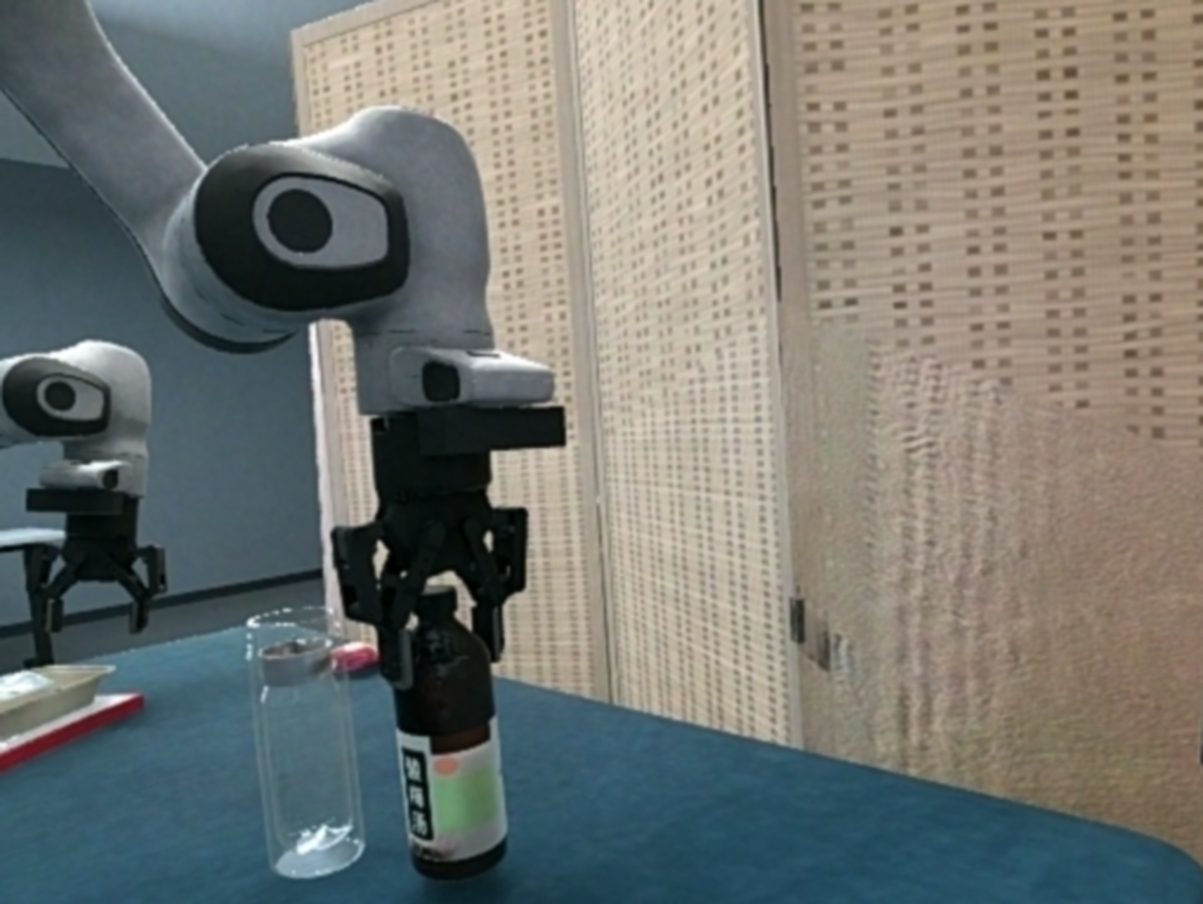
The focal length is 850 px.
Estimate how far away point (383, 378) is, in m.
0.50
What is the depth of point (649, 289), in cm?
101.2
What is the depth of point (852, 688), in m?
0.79
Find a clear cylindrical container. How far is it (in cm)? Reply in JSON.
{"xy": [321, 827], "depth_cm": 59.6}
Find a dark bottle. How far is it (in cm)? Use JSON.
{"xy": [456, 768], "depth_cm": 53.3}
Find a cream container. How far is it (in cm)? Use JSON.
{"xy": [34, 711], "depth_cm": 92.5}
